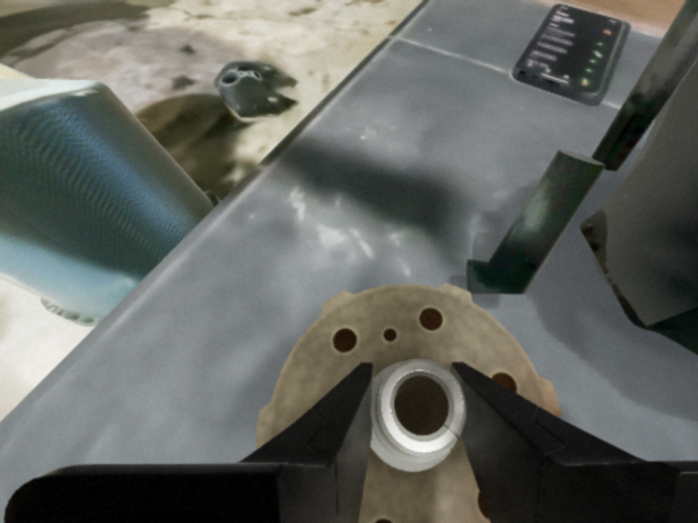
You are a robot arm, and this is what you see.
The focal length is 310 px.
Does the black smartphone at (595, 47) appear on the right-hand side relative to the gripper? Answer: Yes.
Forward gap along the approach axis between gripper tips and the black smartphone? Answer: Around 22.0 centimetres.
